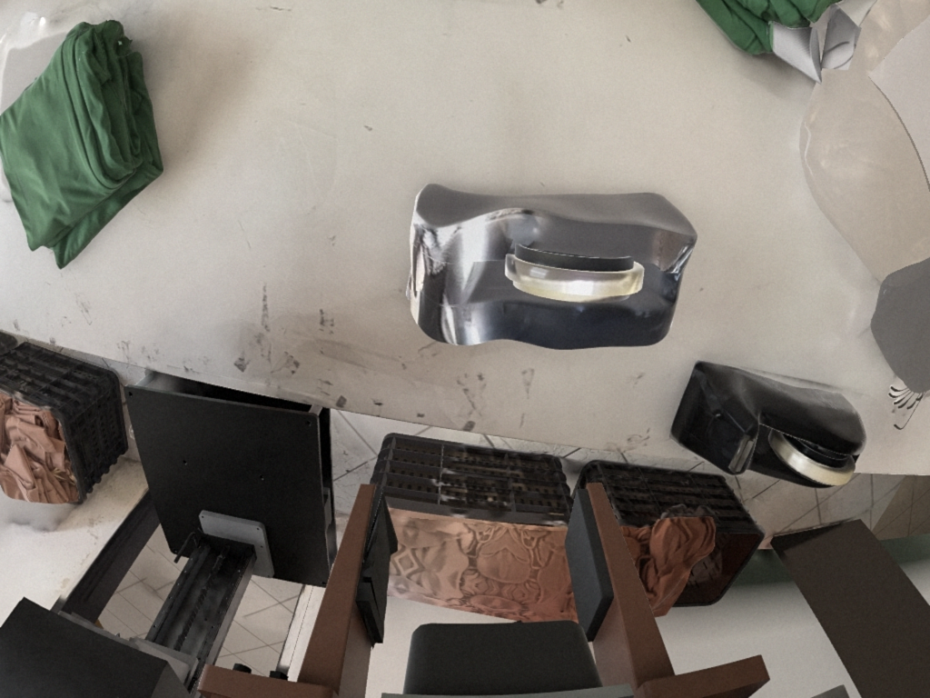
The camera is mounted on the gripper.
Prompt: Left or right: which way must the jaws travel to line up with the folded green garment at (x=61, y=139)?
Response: left

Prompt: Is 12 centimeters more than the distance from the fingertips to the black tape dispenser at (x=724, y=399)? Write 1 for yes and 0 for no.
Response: 0

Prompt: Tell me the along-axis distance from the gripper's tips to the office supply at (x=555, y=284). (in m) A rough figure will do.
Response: about 0.15 meters

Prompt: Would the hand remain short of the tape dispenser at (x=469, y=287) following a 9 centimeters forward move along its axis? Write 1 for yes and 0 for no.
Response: 1

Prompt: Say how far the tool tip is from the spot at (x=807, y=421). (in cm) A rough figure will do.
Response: about 34 centimeters

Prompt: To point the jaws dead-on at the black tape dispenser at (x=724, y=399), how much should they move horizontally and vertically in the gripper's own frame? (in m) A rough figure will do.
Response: 0.20 meters right, then 0.10 meters down

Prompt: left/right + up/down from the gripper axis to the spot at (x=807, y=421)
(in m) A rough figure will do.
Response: 0.28 meters right, then 0.10 meters down

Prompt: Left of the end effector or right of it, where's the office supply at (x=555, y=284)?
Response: right

